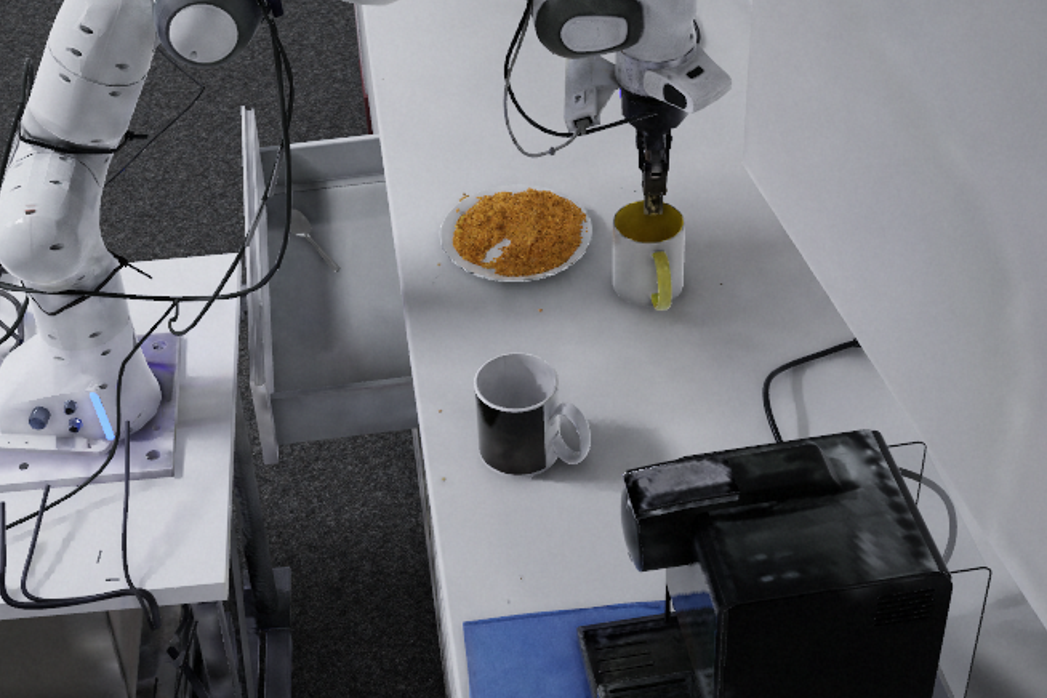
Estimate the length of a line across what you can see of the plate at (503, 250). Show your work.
Real size ≈ 18.7 cm
Opposite edges: (440, 232), (591, 232)
Size in the image = 591 − 440 = 151 px
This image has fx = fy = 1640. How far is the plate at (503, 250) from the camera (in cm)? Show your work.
Depth = focal length × real size ÷ size in the image = 1640 × 18.7 ÷ 151 = 203.1 cm
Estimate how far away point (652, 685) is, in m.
1.441
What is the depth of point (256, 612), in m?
2.654
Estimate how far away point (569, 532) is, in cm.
167.4
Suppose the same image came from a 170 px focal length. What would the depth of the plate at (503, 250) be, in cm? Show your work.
Depth = focal length × real size ÷ size in the image = 170 × 18.7 ÷ 151 = 21.1 cm
